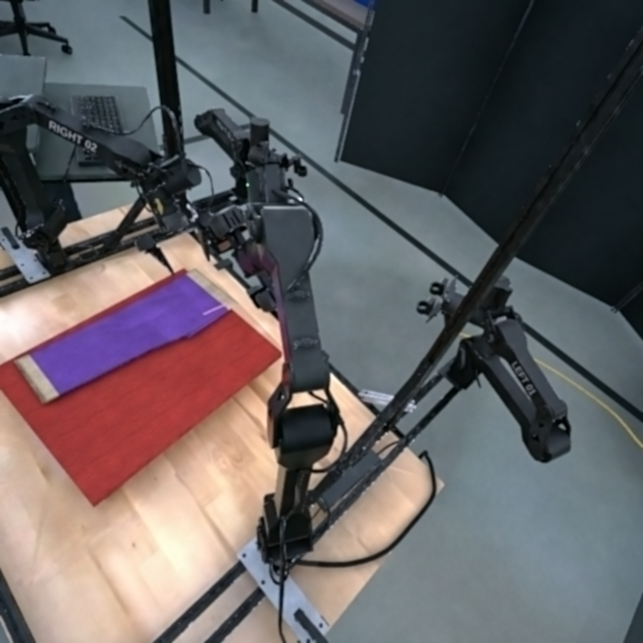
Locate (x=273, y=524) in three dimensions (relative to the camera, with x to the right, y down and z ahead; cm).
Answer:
(-7.4, 31.3, 64.4)

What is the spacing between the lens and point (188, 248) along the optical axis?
49.06 inches

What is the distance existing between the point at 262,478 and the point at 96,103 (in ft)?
4.83

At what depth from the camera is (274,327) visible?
3.679ft

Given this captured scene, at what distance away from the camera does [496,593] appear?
5.163 ft

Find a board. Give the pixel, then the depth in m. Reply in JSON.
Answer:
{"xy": [175, 382], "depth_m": 0.885}

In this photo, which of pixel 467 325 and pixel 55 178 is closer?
pixel 55 178

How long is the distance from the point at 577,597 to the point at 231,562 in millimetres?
1565

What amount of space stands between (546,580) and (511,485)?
361 mm

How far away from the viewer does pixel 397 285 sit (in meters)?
2.54

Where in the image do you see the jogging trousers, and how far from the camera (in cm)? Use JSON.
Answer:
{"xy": [148, 318], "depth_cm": 96.2}

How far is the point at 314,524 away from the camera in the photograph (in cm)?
83.0

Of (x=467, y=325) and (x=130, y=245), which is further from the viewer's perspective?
(x=467, y=325)

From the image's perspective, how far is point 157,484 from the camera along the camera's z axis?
0.82m

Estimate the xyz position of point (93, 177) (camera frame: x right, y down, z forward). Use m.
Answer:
(-0.713, -0.452, 1.311)

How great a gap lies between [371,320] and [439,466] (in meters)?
0.83

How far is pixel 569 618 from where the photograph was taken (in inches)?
61.63

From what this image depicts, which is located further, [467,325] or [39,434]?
[467,325]

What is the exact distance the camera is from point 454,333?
67.8 cm
